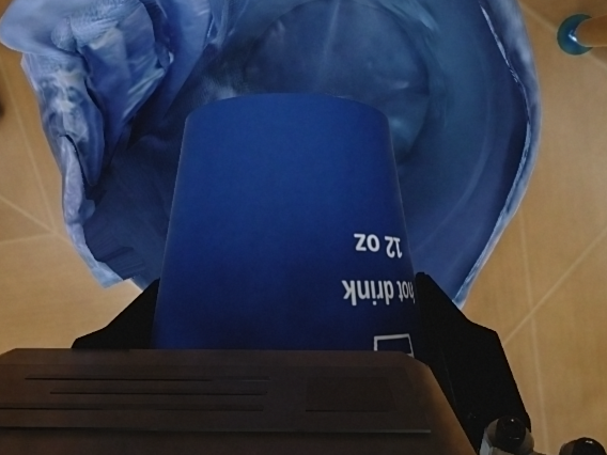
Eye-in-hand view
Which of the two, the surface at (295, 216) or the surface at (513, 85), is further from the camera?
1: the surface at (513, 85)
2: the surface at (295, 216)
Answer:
1: the surface at (513, 85)
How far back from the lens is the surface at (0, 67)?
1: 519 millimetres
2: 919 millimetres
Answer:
1: 519 millimetres
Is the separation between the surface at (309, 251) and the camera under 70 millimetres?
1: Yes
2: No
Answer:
2: No
